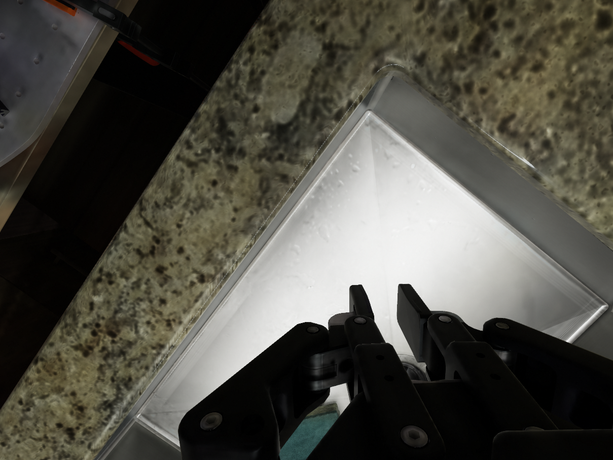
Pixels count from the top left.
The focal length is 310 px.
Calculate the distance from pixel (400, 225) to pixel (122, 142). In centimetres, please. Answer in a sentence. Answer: They're about 108.1 cm apart.
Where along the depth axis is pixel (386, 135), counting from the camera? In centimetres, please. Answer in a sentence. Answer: I'd say 36.7 cm.
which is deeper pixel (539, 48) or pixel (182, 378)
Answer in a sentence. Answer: I'd go with pixel (182, 378).
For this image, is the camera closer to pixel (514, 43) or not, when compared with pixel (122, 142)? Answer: yes
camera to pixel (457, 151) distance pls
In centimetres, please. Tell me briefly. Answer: Estimated at 28.6 cm.
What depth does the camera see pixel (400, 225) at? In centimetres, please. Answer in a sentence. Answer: It's roughly 38.6 cm from the lens.
